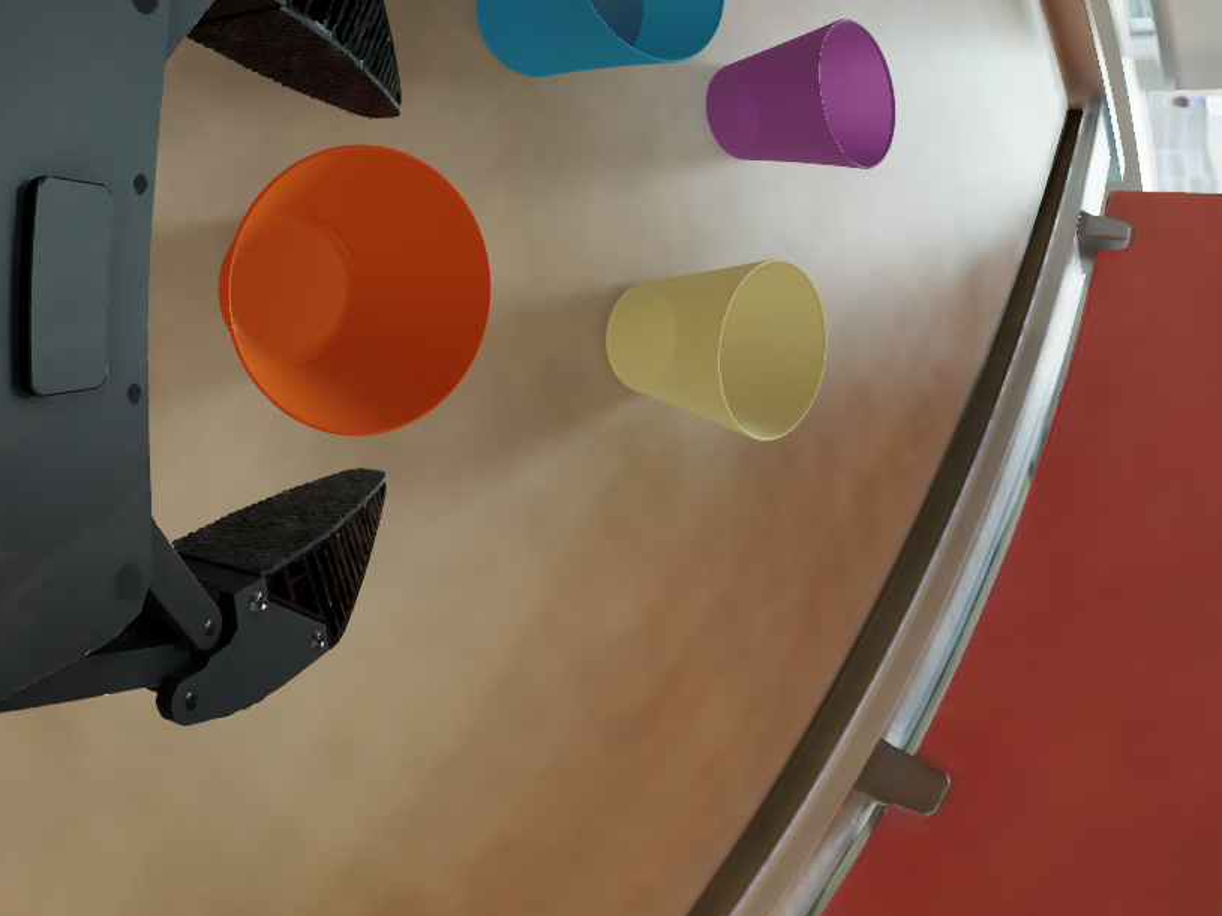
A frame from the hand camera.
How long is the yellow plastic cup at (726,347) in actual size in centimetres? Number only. 10.2
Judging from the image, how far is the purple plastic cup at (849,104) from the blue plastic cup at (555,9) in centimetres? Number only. 20.9
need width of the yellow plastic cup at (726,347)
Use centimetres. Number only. 6.9
